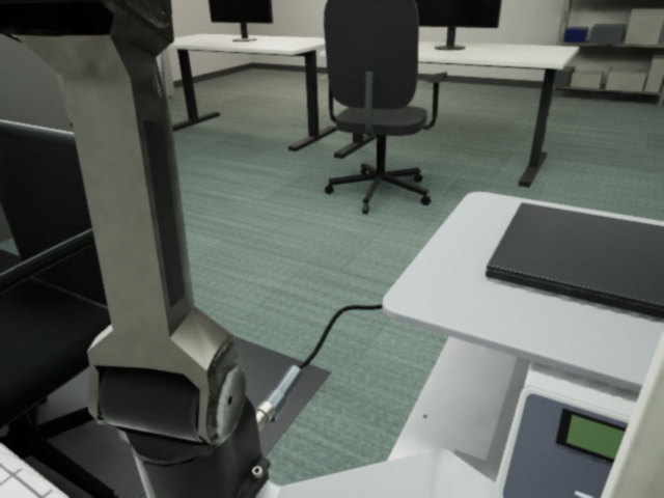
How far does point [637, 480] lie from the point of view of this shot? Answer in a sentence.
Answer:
From the look of it, point [637, 480] is 0.9 feet from the camera.
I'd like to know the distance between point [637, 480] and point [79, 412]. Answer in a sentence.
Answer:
The real-world distance between point [637, 480] and point [79, 412] is approximately 4.8 feet.
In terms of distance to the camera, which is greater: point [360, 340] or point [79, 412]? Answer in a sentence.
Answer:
Between point [79, 412] and point [360, 340], the one that lies farther from the camera is point [360, 340].
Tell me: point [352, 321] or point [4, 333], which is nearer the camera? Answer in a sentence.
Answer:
Between point [352, 321] and point [4, 333], the one that comes first in depth is point [4, 333].
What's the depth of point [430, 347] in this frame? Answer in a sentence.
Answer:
From the viewpoint of this photo, point [430, 347] is 5.8 feet away.
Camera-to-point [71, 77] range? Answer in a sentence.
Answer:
From the lens, point [71, 77] is about 0.9 feet away.
